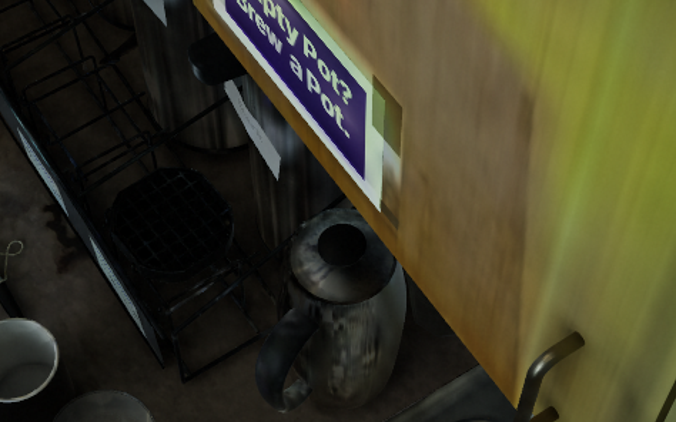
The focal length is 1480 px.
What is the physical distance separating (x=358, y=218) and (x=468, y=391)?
0.243 m

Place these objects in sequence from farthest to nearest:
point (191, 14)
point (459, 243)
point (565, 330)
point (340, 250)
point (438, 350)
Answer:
1. point (438, 350)
2. point (191, 14)
3. point (340, 250)
4. point (459, 243)
5. point (565, 330)

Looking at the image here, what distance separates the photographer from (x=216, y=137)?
1483mm

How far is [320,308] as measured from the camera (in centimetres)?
121.2

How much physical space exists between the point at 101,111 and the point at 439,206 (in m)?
0.798

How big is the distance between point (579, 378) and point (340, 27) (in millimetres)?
232

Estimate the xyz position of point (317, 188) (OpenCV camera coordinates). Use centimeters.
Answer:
(-1.8, -1.9, 129.7)

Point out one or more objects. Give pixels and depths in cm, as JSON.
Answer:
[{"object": "black rack", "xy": [22, 129], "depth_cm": 144.2}, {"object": "steel coffee pot", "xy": [335, 338], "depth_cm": 123.9}]

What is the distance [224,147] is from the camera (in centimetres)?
150.0

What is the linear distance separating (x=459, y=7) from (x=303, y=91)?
0.856ft

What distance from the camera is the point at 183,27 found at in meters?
1.335

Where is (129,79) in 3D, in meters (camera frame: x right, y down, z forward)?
(-0.223, -0.141, 1.578)

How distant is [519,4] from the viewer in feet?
2.060

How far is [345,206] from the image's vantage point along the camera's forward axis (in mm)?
1322

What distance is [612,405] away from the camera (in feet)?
2.481

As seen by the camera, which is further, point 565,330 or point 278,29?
point 278,29

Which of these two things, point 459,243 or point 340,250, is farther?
point 340,250

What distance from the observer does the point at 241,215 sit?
1491 millimetres
